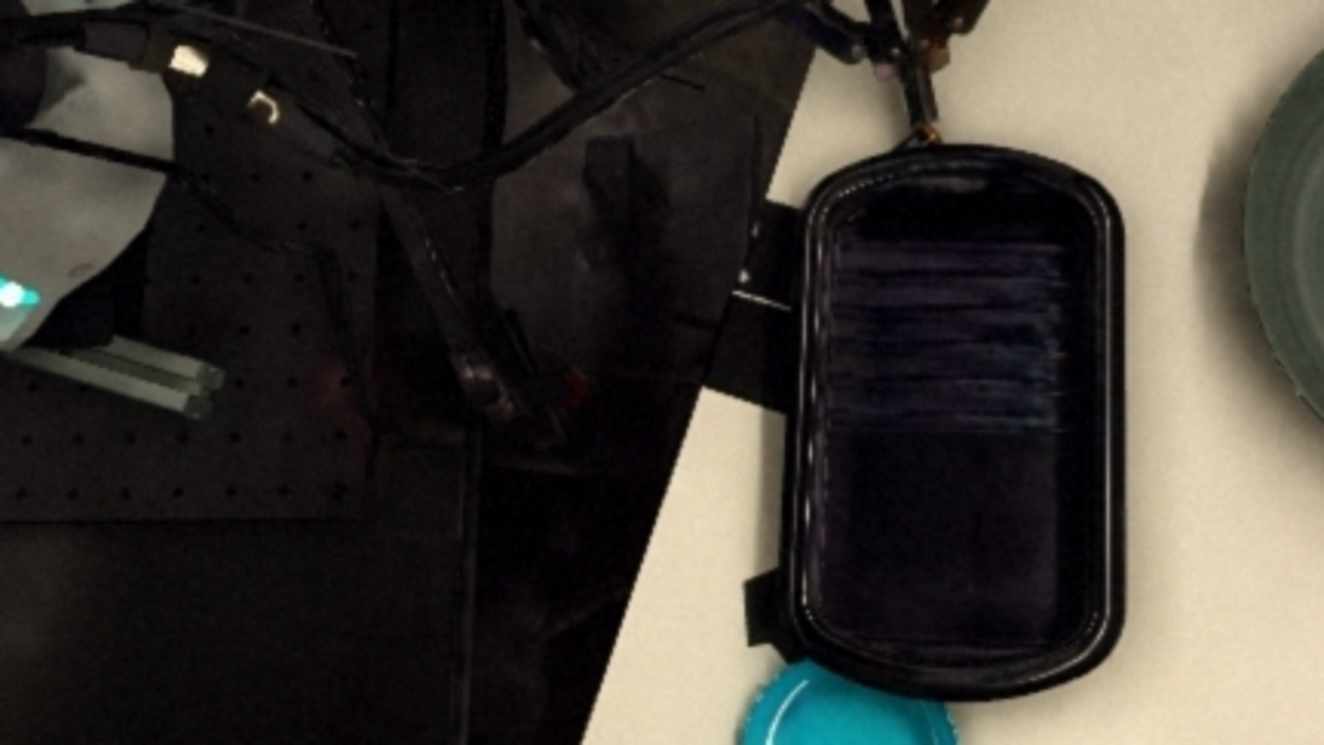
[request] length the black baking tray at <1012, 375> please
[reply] Around 10.1in long.
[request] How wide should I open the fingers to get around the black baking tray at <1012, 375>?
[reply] Roughly 6.1in.
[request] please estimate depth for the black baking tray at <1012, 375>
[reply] 29.6in or so.
